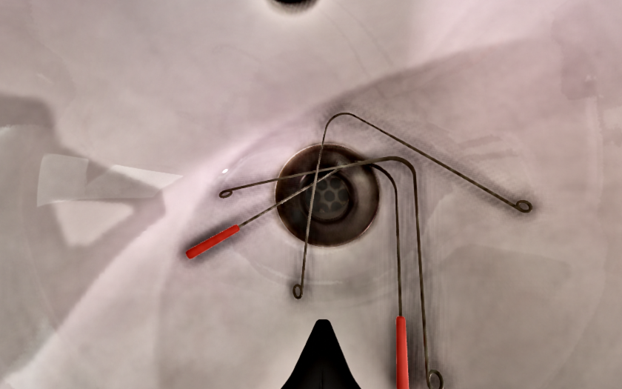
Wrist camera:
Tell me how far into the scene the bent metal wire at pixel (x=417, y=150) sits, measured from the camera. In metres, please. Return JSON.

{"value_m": 0.159}

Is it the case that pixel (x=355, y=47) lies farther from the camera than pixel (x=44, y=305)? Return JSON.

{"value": true}

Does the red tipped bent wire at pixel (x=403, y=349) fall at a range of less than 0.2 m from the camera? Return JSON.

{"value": true}

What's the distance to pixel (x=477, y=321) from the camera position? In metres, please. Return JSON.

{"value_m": 0.132}

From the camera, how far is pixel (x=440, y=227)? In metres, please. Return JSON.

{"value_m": 0.173}

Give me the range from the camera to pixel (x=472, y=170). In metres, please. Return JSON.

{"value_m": 0.164}

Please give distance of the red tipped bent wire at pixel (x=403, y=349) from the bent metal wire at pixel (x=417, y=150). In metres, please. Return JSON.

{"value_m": 0.111}

